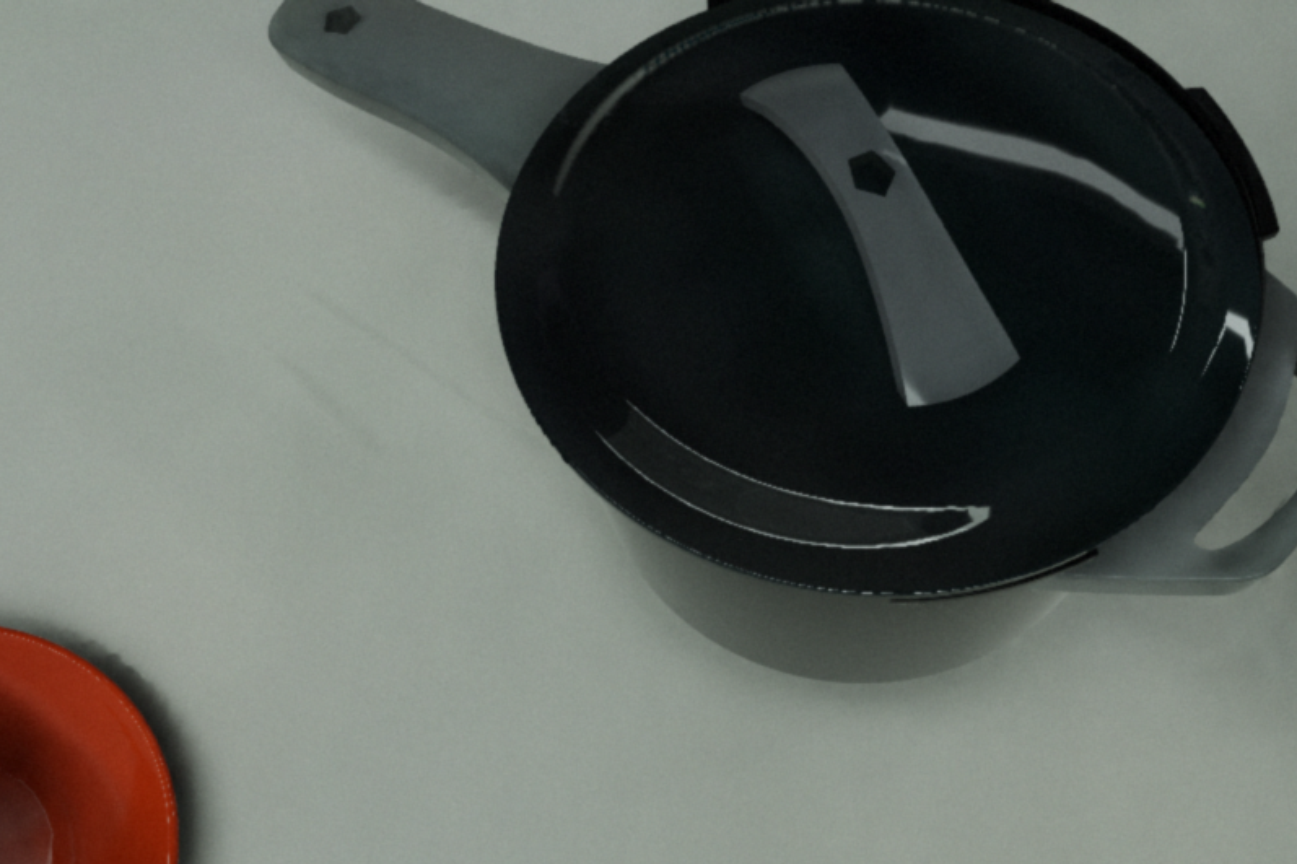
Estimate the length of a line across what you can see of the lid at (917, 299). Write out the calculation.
Real size ≈ 11.1 cm
Endpoints: (495, 299), (1260, 299)
Size in pixels = 1260 - 495 = 765 px
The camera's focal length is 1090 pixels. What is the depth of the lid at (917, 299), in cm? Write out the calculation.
Depth = focal length · real size / size in pixels = 1090 · 11.1 / 765 = 15.8 cm
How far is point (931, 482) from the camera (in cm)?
14.3
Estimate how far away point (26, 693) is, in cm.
21.7
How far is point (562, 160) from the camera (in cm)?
17.4
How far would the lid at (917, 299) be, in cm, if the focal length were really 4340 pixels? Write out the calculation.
Depth = focal length · real size / size in pixels = 4340 · 11.1 / 765 = 63.0 cm
